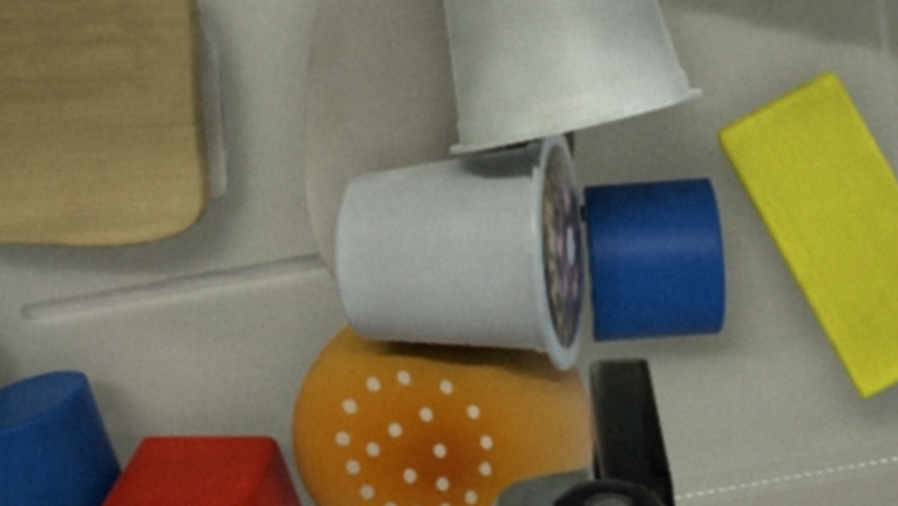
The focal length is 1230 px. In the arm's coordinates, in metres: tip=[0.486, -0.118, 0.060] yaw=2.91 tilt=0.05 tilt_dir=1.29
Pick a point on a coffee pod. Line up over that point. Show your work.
Coffee pod: pixel (456, 279)
Where the gripper would land: (677, 171)
Error right in the image ≈ -0.047 m
Error up in the image ≈ -0.008 m
Image right, in the arm's axes = (cos(yaw), sin(yaw)) = (cos(2.91), sin(2.91)) = (-0.973, 0.230)
Image up, in the arm's axes = (-sin(yaw), cos(yaw)) = (-0.230, -0.973)
Move = error right × image right + error up × image up = -0.047 × (-0.973, 0.230) + (-0.008) × (-0.230, -0.973) = (0.048, -0.003) m
Goal = tip + move = (0.486, -0.118) + (0.048, -0.003) = (0.534, -0.121) m
Distance to move = √(0.048² + (-0.003)²) = 0.048 m
Lined up already (within 0.02 m)? 0.048 ≥ 0.02, so no
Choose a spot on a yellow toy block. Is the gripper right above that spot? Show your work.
Yellow toy block: pixel (823, 199)
Where the gripper would land: (677, 171)
Error right in the image ≈ 0.031 m
Error up in the image ≈ -0.004 m
Image right, in the arm's axes = (cos(yaw), sin(yaw)) = (cos(2.91), sin(2.91)) = (-0.973, 0.230)
Image up, in the arm's axes = (-sin(yaw), cos(yaw)) = (-0.230, -0.973)
Move = error right × image right + error up × image up = 0.031 × (-0.973, 0.230) + (-0.004) × (-0.230, -0.973) = (-0.029, 0.011) m
Goal = tip + move = (0.486, -0.118) + (-0.029, 0.011) = (0.457, -0.107) m
Distance to move = √((-0.029)² + 0.011²) = 0.031 m
Lined up (within 0.02 m)? 0.031 ≥ 0.02, so no
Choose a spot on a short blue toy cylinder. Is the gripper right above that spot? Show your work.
Short blue toy cylinder: pixel (650, 268)
Where the gripper would land: (677, 171)
Error right in the image ≈ -0.007 m
Error up in the image ≈ -0.016 m
Image right, in the arm's axes = (cos(yaw), sin(yaw)) = (cos(2.91), sin(2.91)) = (-0.973, 0.230)
Image up, in the arm's axes = (-sin(yaw), cos(yaw)) = (-0.230, -0.973)
Move = error right × image right + error up × image up = -0.007 × (-0.973, 0.230) + (-0.016) × (-0.230, -0.973) = (0.010, 0.014) m
Goal = tip + move = (0.486, -0.118) + (0.010, 0.014) = (0.496, -0.104) m
Distance to move = √(0.010² + 0.014²) = 0.017 m
Lined up (within 0.02 m)? 0.017 < 0.02, so yes
